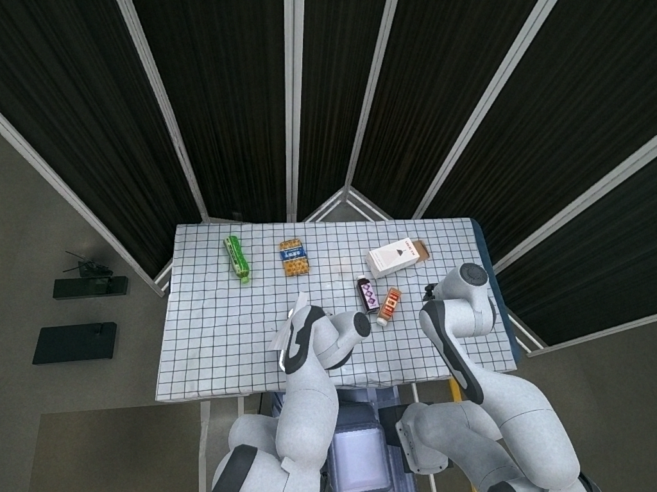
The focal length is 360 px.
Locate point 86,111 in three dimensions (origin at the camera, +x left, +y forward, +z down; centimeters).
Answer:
(77.4, 113.5, -42.9)

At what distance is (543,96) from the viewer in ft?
4.031

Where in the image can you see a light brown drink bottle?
(387,309)

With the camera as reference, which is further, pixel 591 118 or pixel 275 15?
pixel 591 118

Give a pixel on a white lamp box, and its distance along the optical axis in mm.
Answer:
[412, 252], 1521 mm

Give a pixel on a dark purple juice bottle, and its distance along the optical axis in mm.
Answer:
(364, 295), 1445 mm

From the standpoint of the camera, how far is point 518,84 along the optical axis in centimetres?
125.3

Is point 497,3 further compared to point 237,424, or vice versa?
point 497,3

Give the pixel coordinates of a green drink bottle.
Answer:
(234, 250)

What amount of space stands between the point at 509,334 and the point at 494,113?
901 mm

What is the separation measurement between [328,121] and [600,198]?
1138mm

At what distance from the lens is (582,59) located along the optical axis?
1.089 metres

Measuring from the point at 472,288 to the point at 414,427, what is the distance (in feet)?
1.400

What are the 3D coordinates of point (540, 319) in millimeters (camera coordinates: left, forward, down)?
(-1162, 1947, 406)

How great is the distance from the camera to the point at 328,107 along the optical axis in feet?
5.077

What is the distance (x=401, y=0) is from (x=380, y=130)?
0.612m

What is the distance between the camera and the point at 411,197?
203.0cm

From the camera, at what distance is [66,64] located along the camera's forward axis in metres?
1.012

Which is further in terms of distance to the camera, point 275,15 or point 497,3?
point 497,3

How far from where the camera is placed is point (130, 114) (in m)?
1.290

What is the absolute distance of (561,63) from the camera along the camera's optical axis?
1.130 metres
